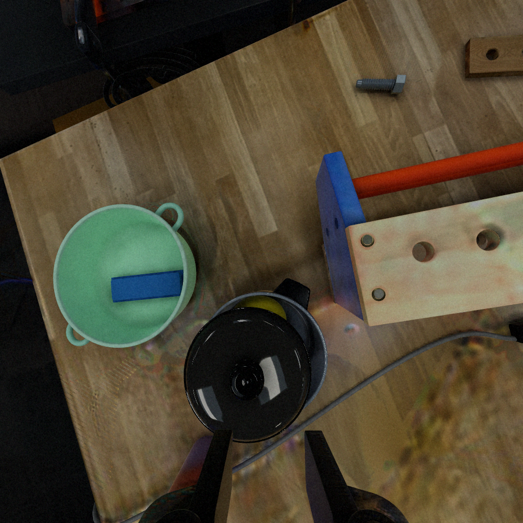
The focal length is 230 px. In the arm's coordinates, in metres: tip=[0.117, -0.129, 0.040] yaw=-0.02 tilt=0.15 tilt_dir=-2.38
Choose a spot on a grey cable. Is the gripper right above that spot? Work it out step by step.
Grey cable: at (516, 337)
Where the gripper would land: (278, 350)
Gap right in the image ≈ 0.253 m
Gap up in the image ≈ 0.000 m
Image right, in the arm's axes = (cos(yaw), sin(yaw)) = (cos(-0.02), sin(-0.02)) = (1.000, -0.020)
Image up, in the arm's axes = (-sin(yaw), cos(yaw)) = (0.020, 1.000)
Move = gap right × image right + gap up × image up = 0.253 × (1.000, -0.020) + 0.000 × (0.020, 1.000) = (0.253, -0.005) m
Goal = tip + move = (0.117, -0.129) + (0.253, -0.005) = (0.370, -0.134) m
Length of the move = √(0.253² + (-0.005)²) = 0.253 m
Lined up (within 0.02 m)? 0.253 ≥ 0.02, so no
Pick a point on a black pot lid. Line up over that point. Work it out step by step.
Black pot lid: at (256, 370)
Where the gripper would land: (278, 350)
Gap right in the image ≈ -0.018 m
Gap up in the image ≈ -0.010 m
Image right, in the arm's axes = (cos(yaw), sin(yaw)) = (cos(-0.02), sin(-0.02)) = (1.000, -0.020)
Image up, in the arm's axes = (-sin(yaw), cos(yaw)) = (0.020, 1.000)
Move = gap right × image right + gap up × image up = -0.018 × (1.000, -0.020) + (-0.010) × (0.020, 1.000) = (-0.018, -0.010) m
Goal = tip + move = (0.117, -0.129) + (-0.018, -0.010) = (0.099, -0.139) m
Length of the move = √((-0.018)² + (-0.010)²) = 0.021 m
Lined up before moving (within 0.02 m)? 0.021 ≥ 0.02, so no
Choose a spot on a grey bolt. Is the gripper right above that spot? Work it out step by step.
Grey bolt: at (375, 82)
Where the gripper would land: (278, 350)
Gap right in the image ≈ 0.112 m
Gap up in the image ≈ 0.291 m
Image right, in the arm's axes = (cos(yaw), sin(yaw)) = (cos(-0.02), sin(-0.02)) = (1.000, -0.020)
Image up, in the arm's axes = (-sin(yaw), cos(yaw)) = (0.020, 1.000)
Move = gap right × image right + gap up × image up = 0.112 × (1.000, -0.020) + 0.291 × (0.020, 1.000) = (0.118, 0.289) m
Goal = tip + move = (0.117, -0.129) + (0.118, 0.289) = (0.235, 0.160) m
Length of the move = √(0.118² + 0.289²) = 0.312 m
Lined up (within 0.02 m)? 0.312 ≥ 0.02, so no
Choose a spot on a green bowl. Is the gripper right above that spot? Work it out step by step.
Green bowl: at (149, 243)
Where the gripper would land: (278, 350)
Gap right in the image ≈ -0.170 m
Gap up in the image ≈ 0.109 m
Image right, in the arm's axes = (cos(yaw), sin(yaw)) = (cos(-0.02), sin(-0.02)) = (1.000, -0.020)
Image up, in the arm's axes = (-sin(yaw), cos(yaw)) = (0.020, 1.000)
Move = gap right × image right + gap up × image up = -0.170 × (1.000, -0.020) + 0.109 × (0.020, 1.000) = (-0.168, 0.112) m
Goal = tip + move = (0.117, -0.129) + (-0.168, 0.112) = (-0.051, -0.017) m
Length of the move = √((-0.168)² + 0.112²) = 0.202 m
Lined up (within 0.02 m)? 0.202 ≥ 0.02, so no
